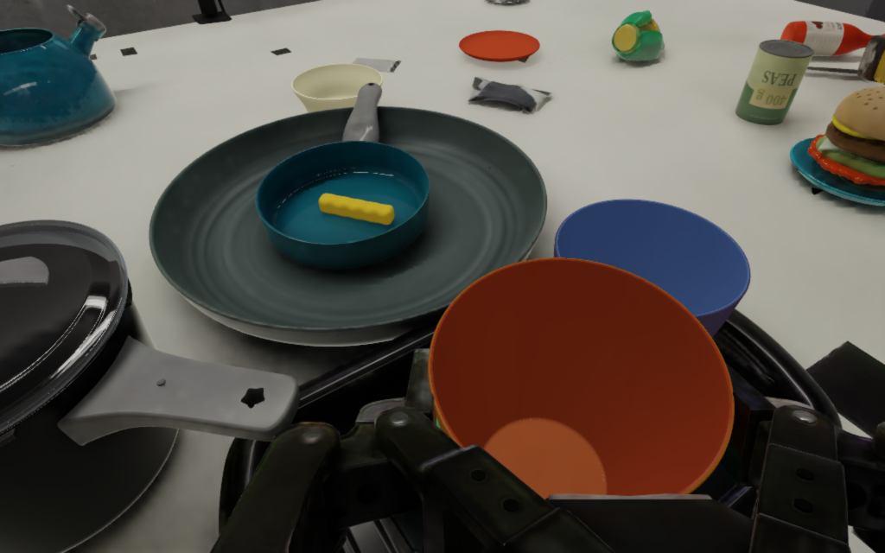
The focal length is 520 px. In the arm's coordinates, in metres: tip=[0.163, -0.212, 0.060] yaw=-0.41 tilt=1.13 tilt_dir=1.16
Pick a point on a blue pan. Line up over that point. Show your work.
Blue pan: pixel (334, 247)
Going straight down, the gripper lands at: (535, 445)
Gap right in the picture: about -0.101 m
Gap up in the picture: about 0.132 m
Picture right, in the arm's axes = (cos(yaw), sin(yaw)) = (cos(-0.41), sin(-0.41)) = (0.917, -0.399)
Picture up, in the arm's axes = (-sin(yaw), cos(yaw)) = (0.399, 0.917)
Move = gap right * picture right + gap up * picture up = -0.101 * (0.917, -0.399) + 0.132 * (0.399, 0.917) = (-0.040, 0.161) m
New position = tip + move = (0.163, -0.212) + (-0.040, 0.161) = (0.123, -0.051) m
Length of the move = sqrt((-0.040)^2 + 0.161^2) = 0.166 m
Already lined up (within 0.02 m)? 0.166 >= 0.02, so no
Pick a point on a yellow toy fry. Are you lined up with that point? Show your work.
Yellow toy fry: pixel (346, 207)
Going straight down, the gripper lands at: (535, 445)
Gap right in the picture: about -0.102 m
Gap up in the picture: about 0.185 m
Picture right, in the arm's axes = (cos(yaw), sin(yaw)) = (cos(-0.41), sin(-0.41)) = (0.917, -0.399)
Picture up, in the arm's axes = (-sin(yaw), cos(yaw)) = (0.399, 0.917)
Move = gap right * picture right + gap up * picture up = -0.102 * (0.917, -0.399) + 0.185 * (0.399, 0.917) = (-0.020, 0.210) m
New position = tip + move = (0.163, -0.212) + (-0.020, 0.210) = (0.143, -0.002) m
Length of the move = sqrt((-0.020)^2 + 0.210^2) = 0.211 m
Lined up (within 0.02 m)? 0.211 >= 0.02, so no
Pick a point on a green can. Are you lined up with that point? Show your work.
Green can: pixel (783, 62)
Going straight down, the gripper lands at: (535, 445)
Gap right in the picture: about 0.251 m
Gap up in the picture: about 0.348 m
Picture right, in the arm's axes = (cos(yaw), sin(yaw)) = (cos(-0.41), sin(-0.41)) = (0.917, -0.399)
Picture up, in the arm's axes = (-sin(yaw), cos(yaw)) = (0.399, 0.917)
Move = gap right * picture right + gap up * picture up = 0.251 * (0.917, -0.399) + 0.348 * (0.399, 0.917) = (0.369, 0.219) m
New position = tip + move = (0.163, -0.212) + (0.369, 0.219) = (0.532, 0.007) m
Length of the move = sqrt(0.369^2 + 0.219^2) = 0.429 m
Lined up (within 0.02 m)? 0.429 >= 0.02, so no
